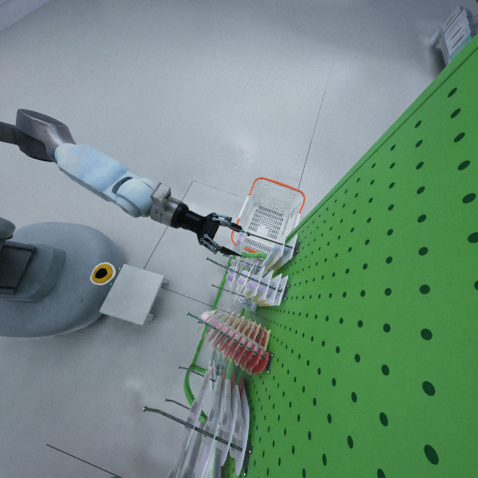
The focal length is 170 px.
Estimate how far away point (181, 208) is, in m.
0.430
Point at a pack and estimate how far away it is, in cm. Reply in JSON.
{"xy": [219, 398], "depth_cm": 36.2}
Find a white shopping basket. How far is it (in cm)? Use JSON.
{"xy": [266, 228], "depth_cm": 126.5}
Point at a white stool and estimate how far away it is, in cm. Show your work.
Position in the image: (134, 281)
Opposite edges: (112, 285), (153, 303)
Span in the image = √((153 - 112)² + (303 - 285)²) = 45 px
Actual span ≈ 23.0 cm
Depth = focal length × actual span / span in the image = 170 × 23.0 / 45 = 86.9 cm
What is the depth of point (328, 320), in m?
0.186
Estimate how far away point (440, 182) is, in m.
0.117
